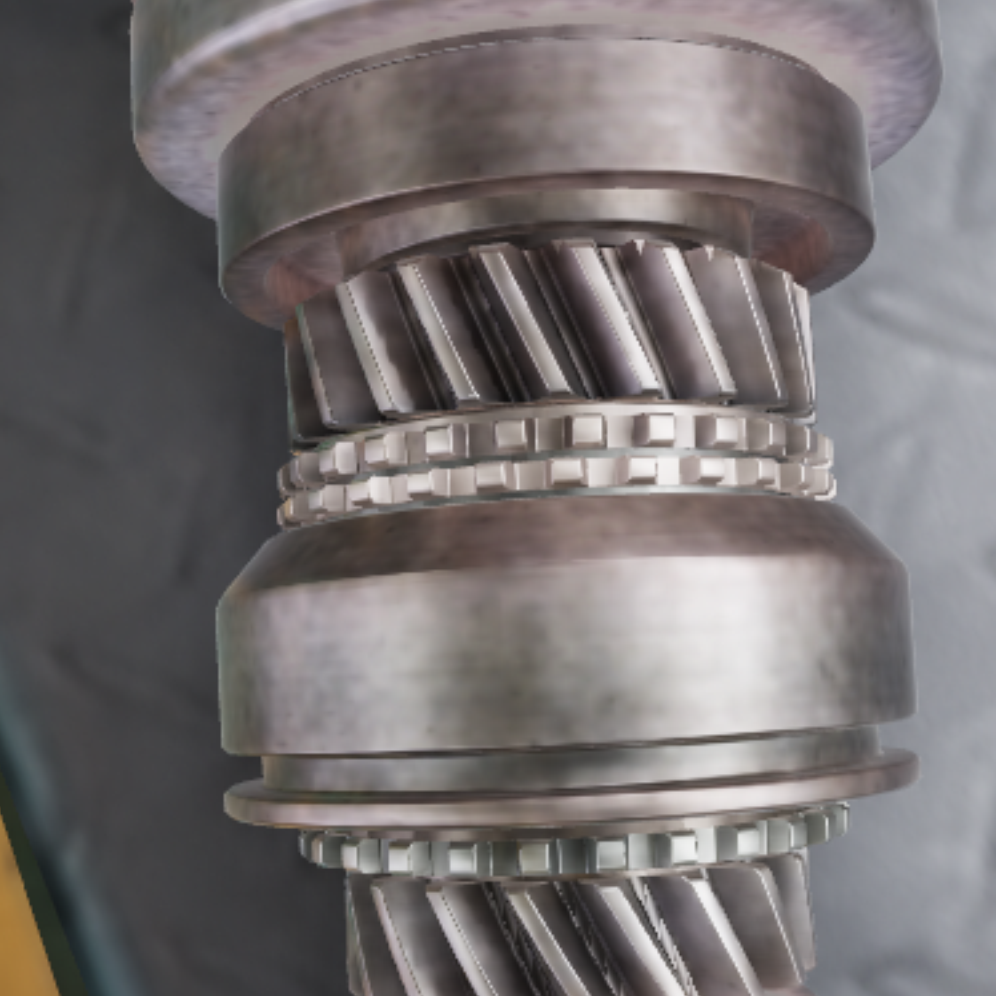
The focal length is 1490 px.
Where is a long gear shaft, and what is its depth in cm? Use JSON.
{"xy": [661, 635], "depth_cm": 12.0}
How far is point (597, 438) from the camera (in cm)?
12.7
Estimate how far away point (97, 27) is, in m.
0.208
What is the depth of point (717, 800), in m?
0.120
